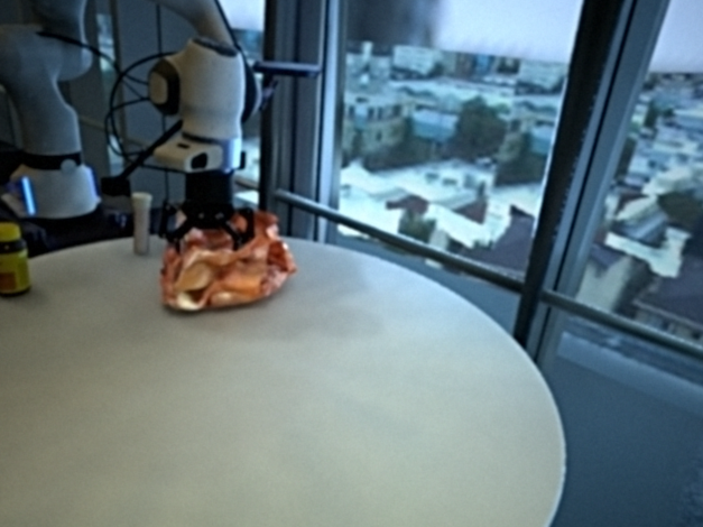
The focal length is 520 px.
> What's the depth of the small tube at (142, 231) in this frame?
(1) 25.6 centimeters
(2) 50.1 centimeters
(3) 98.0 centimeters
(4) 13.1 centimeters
3
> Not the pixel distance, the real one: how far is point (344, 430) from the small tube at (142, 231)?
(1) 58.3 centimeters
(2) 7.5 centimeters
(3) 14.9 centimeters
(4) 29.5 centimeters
1
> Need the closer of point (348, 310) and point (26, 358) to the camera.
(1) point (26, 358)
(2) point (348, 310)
1
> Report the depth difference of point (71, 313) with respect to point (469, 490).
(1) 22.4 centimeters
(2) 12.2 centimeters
1
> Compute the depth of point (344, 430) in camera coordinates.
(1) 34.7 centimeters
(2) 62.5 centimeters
2
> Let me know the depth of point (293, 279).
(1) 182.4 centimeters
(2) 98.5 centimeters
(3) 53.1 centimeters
2
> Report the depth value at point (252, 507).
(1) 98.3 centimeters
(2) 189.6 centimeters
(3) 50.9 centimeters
3
